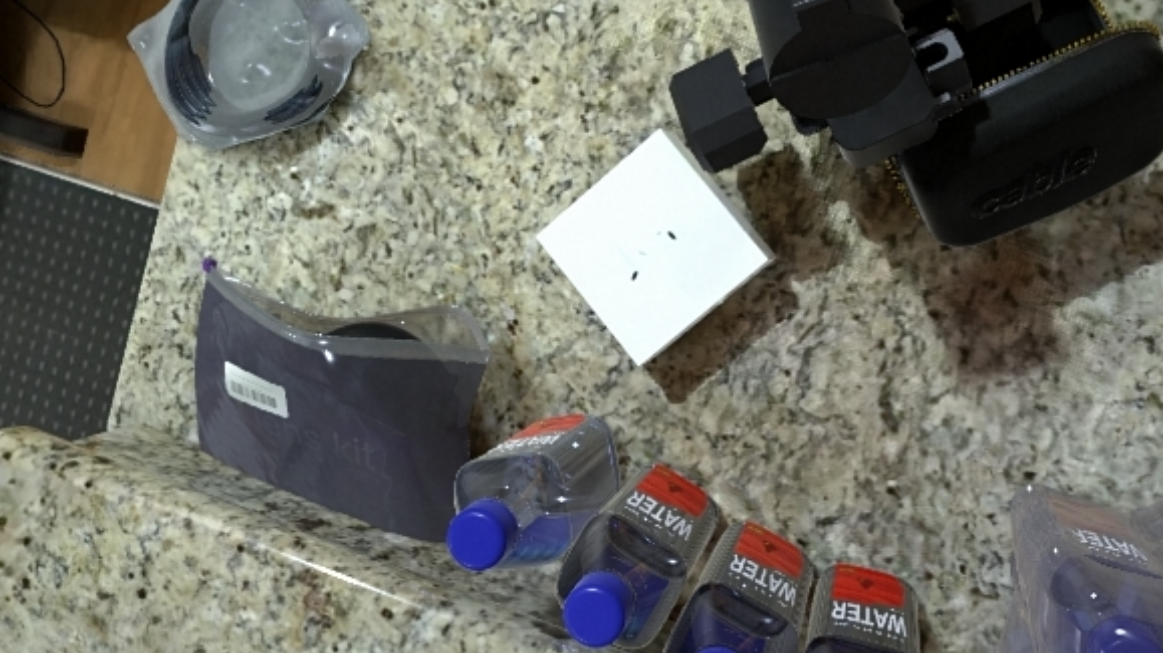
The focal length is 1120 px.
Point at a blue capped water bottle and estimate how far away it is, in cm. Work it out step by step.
Location: (752, 589)
Opposite edges: (692, 594), (797, 648)
Span in pixels = sqrt((797 - 692)^2 + (648 - 594)^2) = 118 px
Real span ≈ 5.8 cm
Depth = focal length * real span / span in pixels = 1120 * 5.8 / 118 = 55.1 cm
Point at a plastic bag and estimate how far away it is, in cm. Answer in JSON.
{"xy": [416, 400], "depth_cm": 65.8}
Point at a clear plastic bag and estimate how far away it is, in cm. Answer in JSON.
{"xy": [258, 3], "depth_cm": 72.5}
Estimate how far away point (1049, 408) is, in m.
0.653
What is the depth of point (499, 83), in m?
0.725
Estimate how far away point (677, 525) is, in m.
0.610
